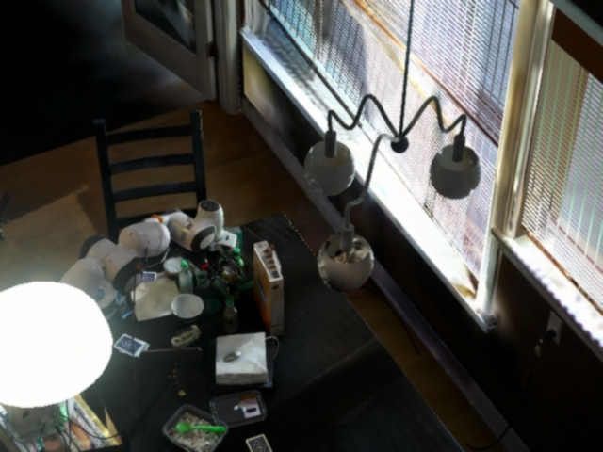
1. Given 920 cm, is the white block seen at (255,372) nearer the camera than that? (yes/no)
yes
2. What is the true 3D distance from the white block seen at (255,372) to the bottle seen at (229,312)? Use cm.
26 cm
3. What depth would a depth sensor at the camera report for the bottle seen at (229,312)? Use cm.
438 cm
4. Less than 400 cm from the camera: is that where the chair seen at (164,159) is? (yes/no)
no
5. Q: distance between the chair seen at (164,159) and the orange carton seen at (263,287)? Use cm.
87 cm
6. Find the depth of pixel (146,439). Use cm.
413 cm
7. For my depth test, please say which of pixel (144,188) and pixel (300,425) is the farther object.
pixel (144,188)
